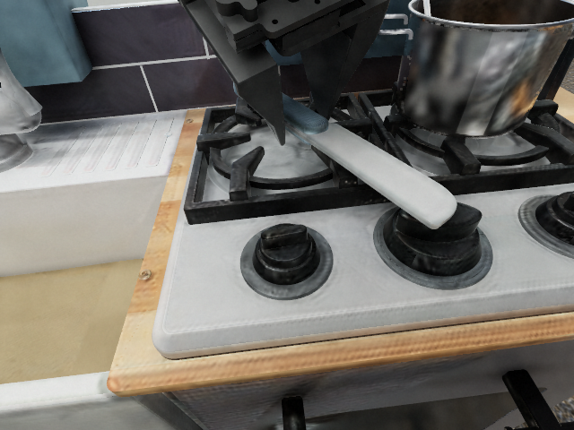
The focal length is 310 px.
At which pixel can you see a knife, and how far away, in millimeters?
[418, 199], 153 millimeters

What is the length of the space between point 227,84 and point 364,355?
282 mm

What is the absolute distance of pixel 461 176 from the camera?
189 mm

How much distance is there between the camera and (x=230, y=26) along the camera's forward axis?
0.12 metres

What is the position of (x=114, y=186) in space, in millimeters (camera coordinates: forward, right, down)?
(256, -141, -23)

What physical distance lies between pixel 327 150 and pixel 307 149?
0.07 meters

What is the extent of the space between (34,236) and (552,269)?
38.3cm

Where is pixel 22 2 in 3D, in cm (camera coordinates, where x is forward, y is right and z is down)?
(23.0, -19.4, -15.7)

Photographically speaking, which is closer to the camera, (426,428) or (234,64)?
(234,64)

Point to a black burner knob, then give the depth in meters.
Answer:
(277, 260), 0.149 meters

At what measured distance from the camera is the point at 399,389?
0.22m

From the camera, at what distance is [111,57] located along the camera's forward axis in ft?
0.96

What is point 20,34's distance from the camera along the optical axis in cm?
24.5

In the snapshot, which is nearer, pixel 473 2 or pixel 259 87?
pixel 259 87

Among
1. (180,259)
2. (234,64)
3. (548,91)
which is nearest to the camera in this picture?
(234,64)

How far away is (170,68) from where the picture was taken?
0.30m

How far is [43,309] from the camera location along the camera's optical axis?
0.941 ft

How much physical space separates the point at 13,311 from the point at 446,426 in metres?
0.44

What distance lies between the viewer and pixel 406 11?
25.8 cm
